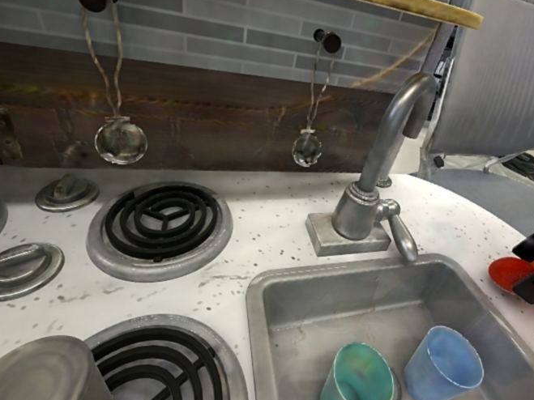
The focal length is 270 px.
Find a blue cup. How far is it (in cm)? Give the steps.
Pixel: (451, 368)
Edges: (404, 382), (473, 347)
Size in pixels = √((473 - 404)² + (382 - 347)²) = 77 px
Real size ≈ 7.6 cm
Depth = focal length · real size / size in pixels = 270 · 7.6 / 77 = 26.6 cm
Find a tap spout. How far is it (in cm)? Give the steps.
Pixel: (424, 94)
Edges: (367, 192), (427, 72)
Size in pixels = √((427 - 367)² + (192 - 72)²) = 134 px
Real size ≈ 12.6 cm
Depth = focal length · real size / size in pixels = 270 · 12.6 / 134 = 25.4 cm
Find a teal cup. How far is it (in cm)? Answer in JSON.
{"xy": [357, 372], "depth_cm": 24.8}
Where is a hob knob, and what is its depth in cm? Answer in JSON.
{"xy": [28, 259], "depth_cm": 21.9}
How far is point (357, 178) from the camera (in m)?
0.449
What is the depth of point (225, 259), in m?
0.272
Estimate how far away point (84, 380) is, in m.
0.117
